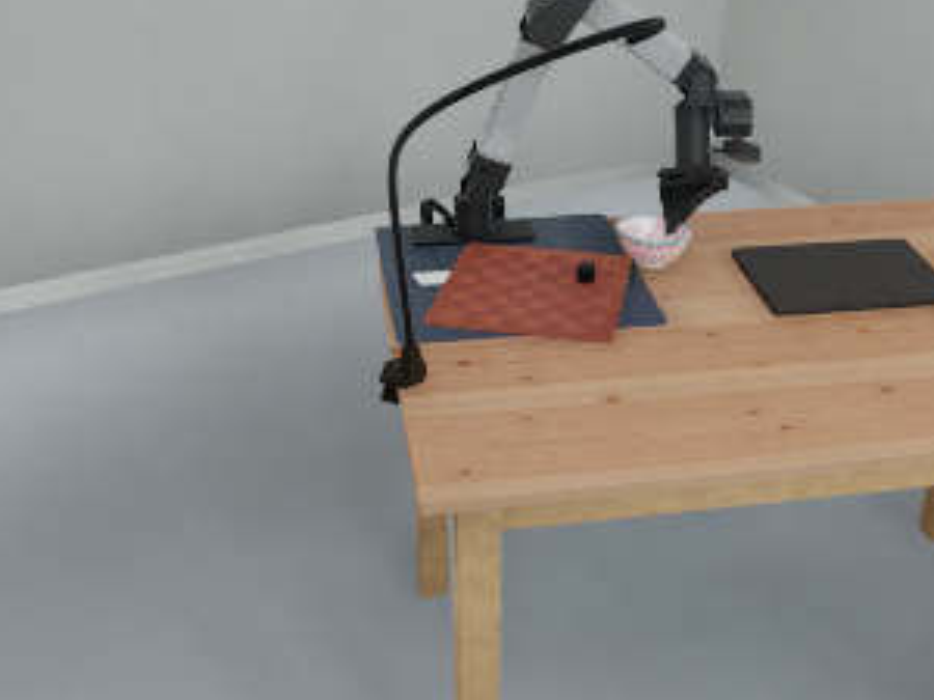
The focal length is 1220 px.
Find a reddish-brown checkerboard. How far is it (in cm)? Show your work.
Pixel: (555, 300)
Edge pixels: (442, 283), (622, 300)
Size in the image = √((622 − 442)² + (300 − 283)²) = 181 px
Actual size ≈ 27.4 cm
Distance = focal length × actual size ÷ size in the image = 1220 × 27.4 ÷ 181 = 184.7 cm
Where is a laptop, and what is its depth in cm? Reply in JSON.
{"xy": [829, 281], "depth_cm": 188.9}
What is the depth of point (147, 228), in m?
3.336
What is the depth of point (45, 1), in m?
2.948
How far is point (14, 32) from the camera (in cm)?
294.1
